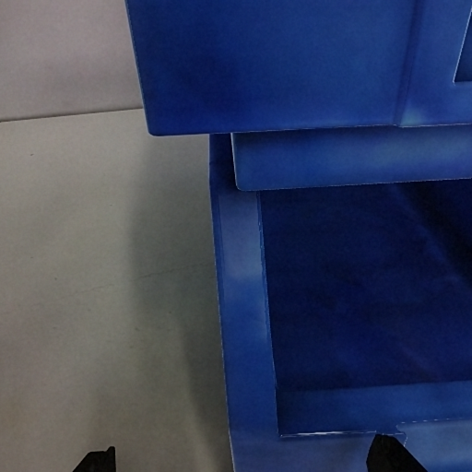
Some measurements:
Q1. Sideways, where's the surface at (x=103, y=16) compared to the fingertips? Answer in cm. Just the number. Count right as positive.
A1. -10.9

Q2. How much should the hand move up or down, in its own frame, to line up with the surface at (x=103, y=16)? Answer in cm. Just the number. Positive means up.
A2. 9.3

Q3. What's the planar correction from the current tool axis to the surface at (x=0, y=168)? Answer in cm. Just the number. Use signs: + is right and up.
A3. -18.2, -1.7

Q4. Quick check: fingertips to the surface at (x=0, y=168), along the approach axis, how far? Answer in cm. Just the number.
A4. 28.2

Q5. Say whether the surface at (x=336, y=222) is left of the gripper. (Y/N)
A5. N

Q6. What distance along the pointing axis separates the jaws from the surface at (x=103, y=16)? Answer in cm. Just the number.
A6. 38.0

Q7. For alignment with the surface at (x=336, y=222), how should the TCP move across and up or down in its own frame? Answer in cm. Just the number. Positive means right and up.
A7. 6.7, -2.4

